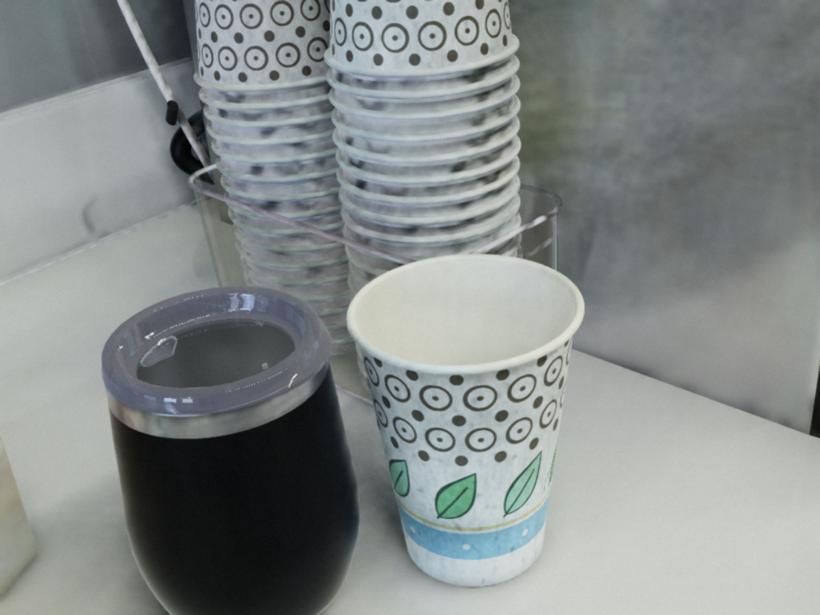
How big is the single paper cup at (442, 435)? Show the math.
Real size ≈ 13.1 cm
Edges: (419, 568), (476, 254)
Apparent size = sqrt((476 - 419)^2 + (568 - 254)^2) = 319 px
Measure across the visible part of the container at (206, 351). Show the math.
Real size ≈ 7.7 cm
Edges: (101, 373), (326, 328)
Apparent size = sqrt((326 - 101)^2 + (373 - 328)^2) = 229 px
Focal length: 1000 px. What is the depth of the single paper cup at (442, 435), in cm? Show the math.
Depth = focal length * real size / apparent size = 1000 * 13.1 / 319 = 41.1 cm
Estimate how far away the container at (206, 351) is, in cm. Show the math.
Depth = focal length * real size / apparent size = 1000 * 7.7 / 229 = 33.6 cm
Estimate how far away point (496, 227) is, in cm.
46.6
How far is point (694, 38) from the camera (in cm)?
43.5
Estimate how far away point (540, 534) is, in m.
0.409
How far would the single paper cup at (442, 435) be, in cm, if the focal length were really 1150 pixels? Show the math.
Depth = focal length * real size / apparent size = 1150 * 13.1 / 319 = 47.2 cm
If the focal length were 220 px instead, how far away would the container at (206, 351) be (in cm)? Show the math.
Depth = focal length * real size / apparent size = 220 * 7.7 / 229 = 7.4 cm
